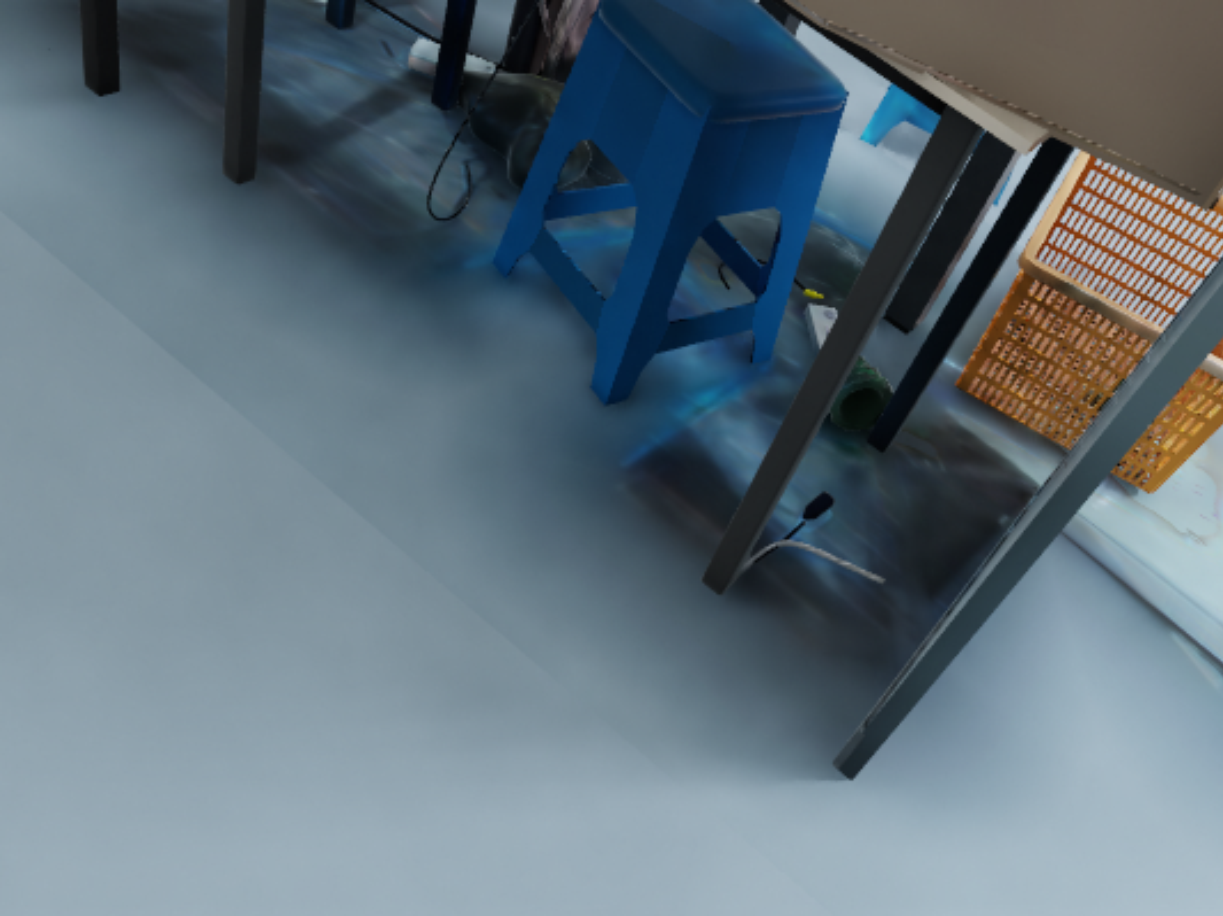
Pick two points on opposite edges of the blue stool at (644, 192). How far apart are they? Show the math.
Actual span ≈ 38.9 cm
Edges: (534, 160), (804, 240)
Span in pixels = √((804 − 534)² + (240 − 160)²) = 282 px
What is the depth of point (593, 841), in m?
1.18
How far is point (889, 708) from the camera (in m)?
1.24
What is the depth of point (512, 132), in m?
1.88
